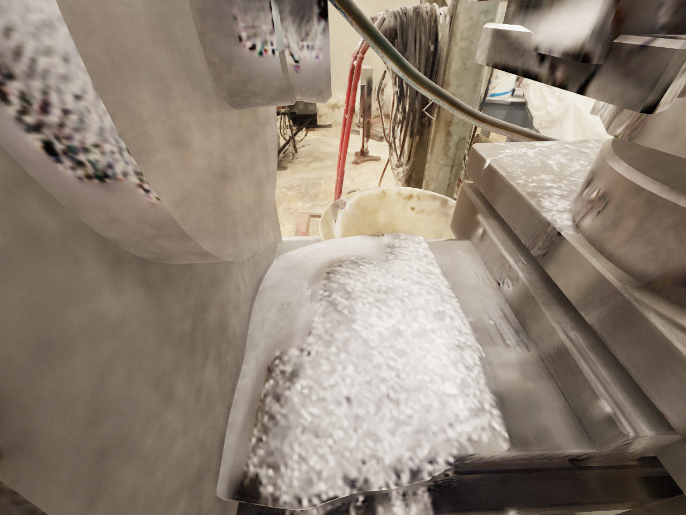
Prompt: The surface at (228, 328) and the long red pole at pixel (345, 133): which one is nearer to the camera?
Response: the surface at (228, 328)

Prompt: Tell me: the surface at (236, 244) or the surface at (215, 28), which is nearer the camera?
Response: the surface at (215, 28)

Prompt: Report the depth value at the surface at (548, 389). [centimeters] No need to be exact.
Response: ~16 cm

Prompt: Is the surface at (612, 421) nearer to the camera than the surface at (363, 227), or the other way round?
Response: the surface at (612, 421)

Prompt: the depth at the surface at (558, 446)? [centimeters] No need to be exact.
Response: ~14 cm

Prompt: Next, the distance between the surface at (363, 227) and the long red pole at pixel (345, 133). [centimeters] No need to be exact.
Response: ~114 cm

